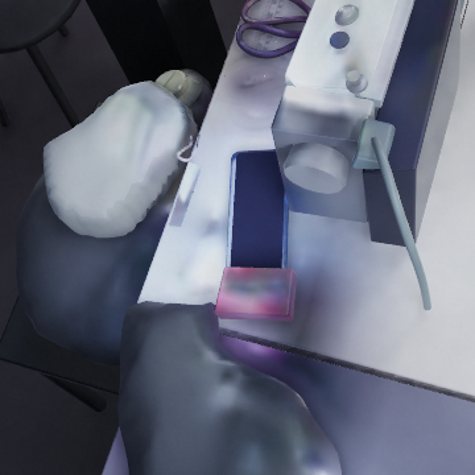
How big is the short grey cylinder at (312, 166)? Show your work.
True size ≈ 6.7 cm
Endpoints: (286, 160), (346, 175)
Size in the image = √((346 - 286)² + (175 - 160)²) = 62 px
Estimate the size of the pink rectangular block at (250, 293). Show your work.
True size ≈ 9.1 cm
Endpoints: (219, 292), (295, 295)
Size in the image = √((295 - 219)² + (295 - 292)²) = 76 px
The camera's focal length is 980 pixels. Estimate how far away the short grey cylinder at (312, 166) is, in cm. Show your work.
Depth = focal length · true size / size in the image = 980 · 6.7 / 62 = 105.9 cm
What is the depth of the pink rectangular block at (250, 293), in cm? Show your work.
Depth = focal length · true size / size in the image = 980 · 9.1 / 76 = 117.3 cm
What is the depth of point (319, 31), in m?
1.07
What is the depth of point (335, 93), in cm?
104.2
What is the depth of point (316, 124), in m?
1.04
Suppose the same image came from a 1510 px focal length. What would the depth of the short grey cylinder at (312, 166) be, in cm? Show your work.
Depth = focal length · true size / size in the image = 1510 · 6.7 / 62 = 163.2 cm
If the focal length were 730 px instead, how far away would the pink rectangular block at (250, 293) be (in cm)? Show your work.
Depth = focal length · true size / size in the image = 730 · 9.1 / 76 = 87.4 cm
